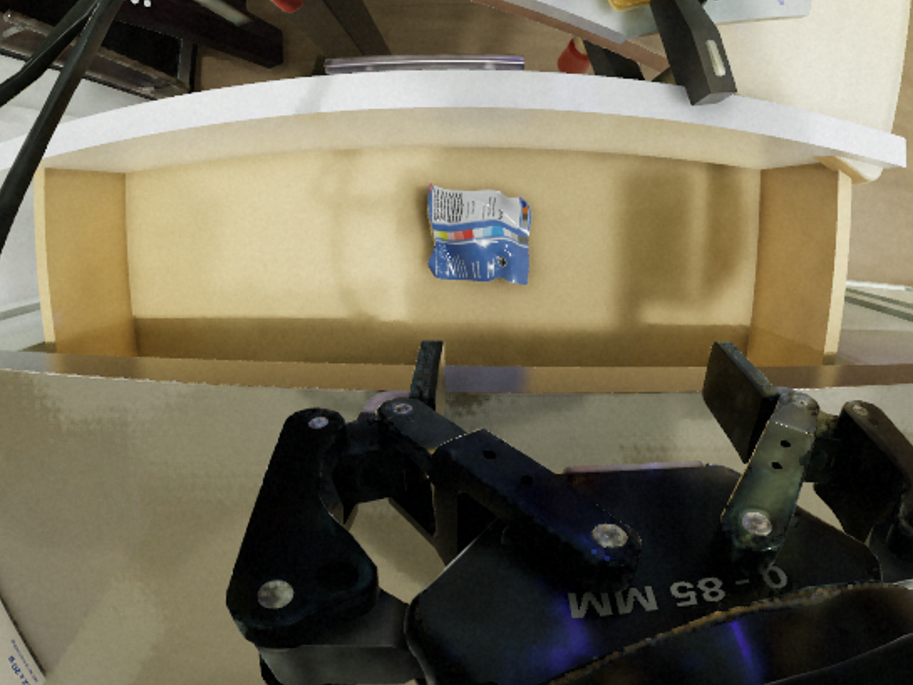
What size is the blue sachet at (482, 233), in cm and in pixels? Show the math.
Physical size ~ 7.0 cm
Endpoints: (430, 230), (527, 236)
Size in pixels = sqrt((527 - 430)**2 + (236 - 230)**2) = 97 px
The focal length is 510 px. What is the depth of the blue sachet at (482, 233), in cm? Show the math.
Depth = focal length * physical size / size in pixels = 510 * 7.0 / 97 = 36.8 cm
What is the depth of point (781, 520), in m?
0.07
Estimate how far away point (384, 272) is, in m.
0.37
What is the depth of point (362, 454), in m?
0.11
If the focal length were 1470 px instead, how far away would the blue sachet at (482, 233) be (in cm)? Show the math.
Depth = focal length * physical size / size in pixels = 1470 * 7.0 / 97 = 106.1 cm
